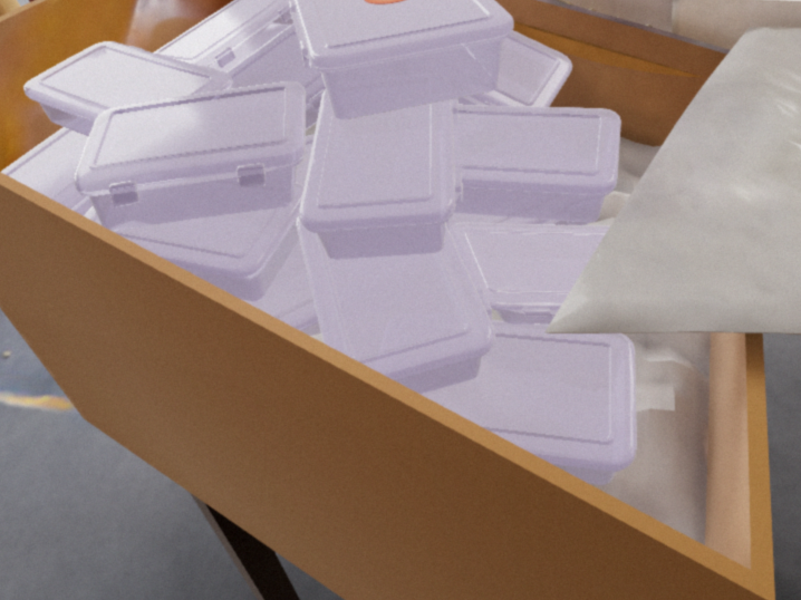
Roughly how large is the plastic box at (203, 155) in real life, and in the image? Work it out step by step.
Physical size ~ 11.0 cm
Opposite edges: (74, 173), (305, 141)
Size in the image = sqrt((305 - 74)**2 + (173 - 141)**2) = 233 px
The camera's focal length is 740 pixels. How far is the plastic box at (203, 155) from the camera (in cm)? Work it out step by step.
Depth = focal length * physical size / size in the image = 740 * 11.0 / 233 = 34.9 cm
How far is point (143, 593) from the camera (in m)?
1.01
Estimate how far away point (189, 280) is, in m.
0.30
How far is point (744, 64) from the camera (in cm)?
36.3
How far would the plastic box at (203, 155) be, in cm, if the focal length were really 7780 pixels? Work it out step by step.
Depth = focal length * physical size / size in the image = 7780 * 11.0 / 233 = 367.3 cm
